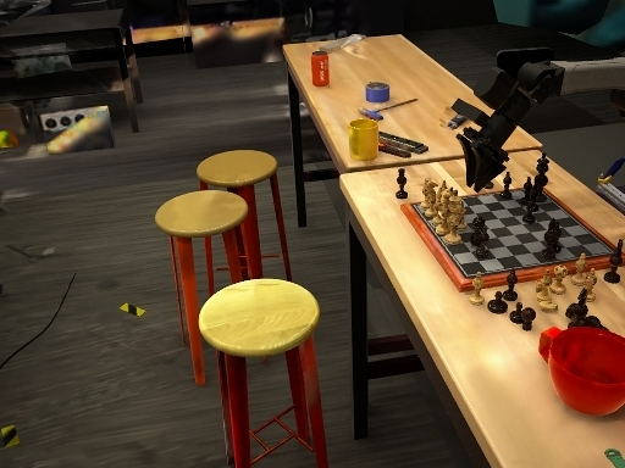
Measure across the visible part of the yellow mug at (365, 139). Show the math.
True size: about 8.3 cm
Edge pixels: (349, 139), (378, 139)
Size in pixels = 378 - 349 = 29 px
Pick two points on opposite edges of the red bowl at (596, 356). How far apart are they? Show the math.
True size: about 14.2 cm
Edge pixels: (581, 326), (581, 413)
Size in pixels = 413 - 326 = 87 px
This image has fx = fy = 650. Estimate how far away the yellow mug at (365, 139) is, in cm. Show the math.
Distance = focal length * true size / size in pixels = 650 * 8.3 / 29 = 186.0 cm
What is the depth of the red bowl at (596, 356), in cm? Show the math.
Distance = focal length * true size / size in pixels = 650 * 14.2 / 87 = 106.1 cm
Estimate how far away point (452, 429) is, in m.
2.28
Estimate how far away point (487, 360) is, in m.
1.12
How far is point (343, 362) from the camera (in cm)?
261.8
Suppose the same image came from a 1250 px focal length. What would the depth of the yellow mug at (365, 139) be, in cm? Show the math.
Distance = focal length * true size / size in pixels = 1250 * 8.3 / 29 = 357.8 cm
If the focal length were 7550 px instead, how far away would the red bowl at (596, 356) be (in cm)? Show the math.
Distance = focal length * true size / size in pixels = 7550 * 14.2 / 87 = 1232.3 cm
